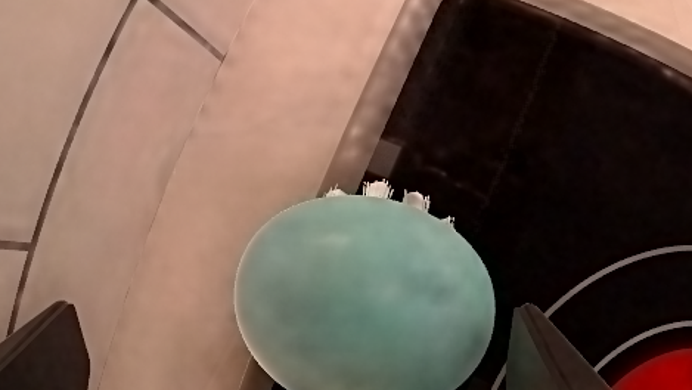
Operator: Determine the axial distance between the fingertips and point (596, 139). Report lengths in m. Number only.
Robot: 0.036
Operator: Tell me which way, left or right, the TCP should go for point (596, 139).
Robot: right
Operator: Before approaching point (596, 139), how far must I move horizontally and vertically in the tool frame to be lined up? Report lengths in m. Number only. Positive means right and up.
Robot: 0.056, 0.023
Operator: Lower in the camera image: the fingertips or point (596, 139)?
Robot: the fingertips
